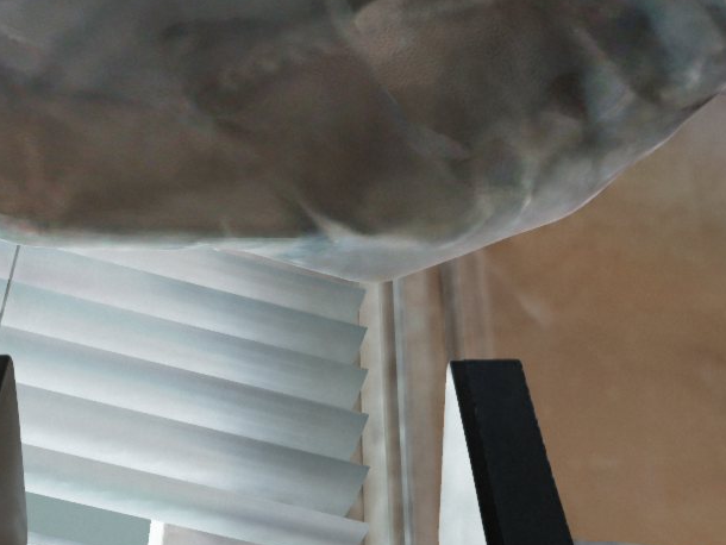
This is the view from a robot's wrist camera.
Depth reading at the point at 392,218 in meters? Format: JSON -> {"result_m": 0.269}
what is distance of the point at 11,57 to the camera
Give it in meters. Format: JSON -> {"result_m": 0.292}
Estimate depth: the point at 650,490. Give it in meters. Format: JSON -> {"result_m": 0.442}
If I'm looking through this camera, how far away is the point at 502,514 in meters? Format: JSON -> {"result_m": 0.120}
